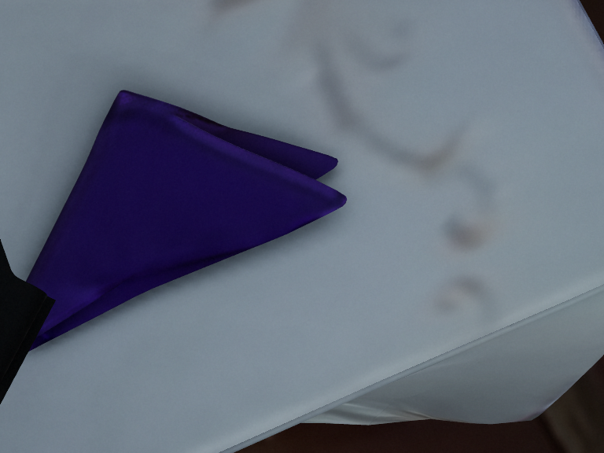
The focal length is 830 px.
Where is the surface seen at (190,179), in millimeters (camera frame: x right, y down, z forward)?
(-67, -28, 498)

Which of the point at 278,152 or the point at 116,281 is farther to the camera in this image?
the point at 278,152

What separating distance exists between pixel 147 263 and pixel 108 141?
7.7 centimetres

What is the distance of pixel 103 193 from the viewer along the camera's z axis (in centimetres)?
49.2

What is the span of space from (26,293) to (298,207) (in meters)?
0.372

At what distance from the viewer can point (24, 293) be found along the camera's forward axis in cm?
13.1

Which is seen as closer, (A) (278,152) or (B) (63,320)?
(B) (63,320)

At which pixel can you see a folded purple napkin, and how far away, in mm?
(135,180), 495 mm

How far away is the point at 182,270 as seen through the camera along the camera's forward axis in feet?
1.610

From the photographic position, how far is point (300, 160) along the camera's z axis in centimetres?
52.2

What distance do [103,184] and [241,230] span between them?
0.086 metres

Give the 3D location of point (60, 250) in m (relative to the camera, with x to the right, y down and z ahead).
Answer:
(-0.141, 0.014, 0.484)

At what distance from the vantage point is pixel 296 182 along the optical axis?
0.502 meters

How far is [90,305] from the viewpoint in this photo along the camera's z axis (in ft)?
1.586

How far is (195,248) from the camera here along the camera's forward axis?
49.3 centimetres

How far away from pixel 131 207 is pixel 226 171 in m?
0.060

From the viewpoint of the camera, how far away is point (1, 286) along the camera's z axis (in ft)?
0.427
